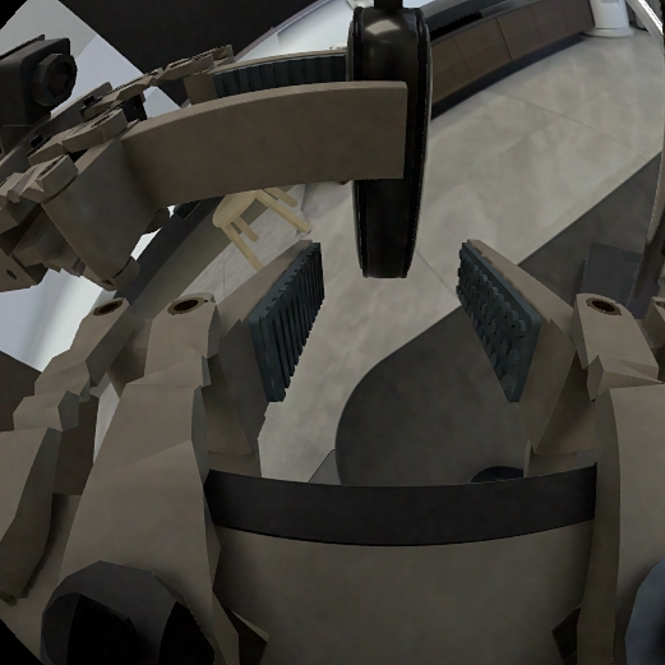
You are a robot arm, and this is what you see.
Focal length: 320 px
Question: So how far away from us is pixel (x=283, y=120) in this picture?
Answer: Relative to the camera, pixel (x=283, y=120) sits at a depth of 0.05 m.

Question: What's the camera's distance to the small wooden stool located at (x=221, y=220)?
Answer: The range from the camera to the small wooden stool located at (x=221, y=220) is 1.19 m.

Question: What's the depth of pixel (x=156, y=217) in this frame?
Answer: The z-distance from the camera to pixel (x=156, y=217) is 0.07 m.

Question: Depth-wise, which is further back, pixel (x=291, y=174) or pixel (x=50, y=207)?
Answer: Of the two, pixel (x=291, y=174) and pixel (x=50, y=207), the farther is pixel (x=291, y=174).

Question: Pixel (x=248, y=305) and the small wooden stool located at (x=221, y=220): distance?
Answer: From pixel (x=248, y=305) to the small wooden stool located at (x=221, y=220) it is 1.30 m.

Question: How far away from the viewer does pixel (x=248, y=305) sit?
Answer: The picture puts pixel (x=248, y=305) at a depth of 0.06 m.

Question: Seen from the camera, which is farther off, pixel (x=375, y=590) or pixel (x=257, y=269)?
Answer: Between pixel (x=375, y=590) and pixel (x=257, y=269), the greater distance from the camera belongs to pixel (x=257, y=269).

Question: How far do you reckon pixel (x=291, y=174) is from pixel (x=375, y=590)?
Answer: Pixel (x=375, y=590) lies at a distance from pixel (x=291, y=174) of about 0.07 m.

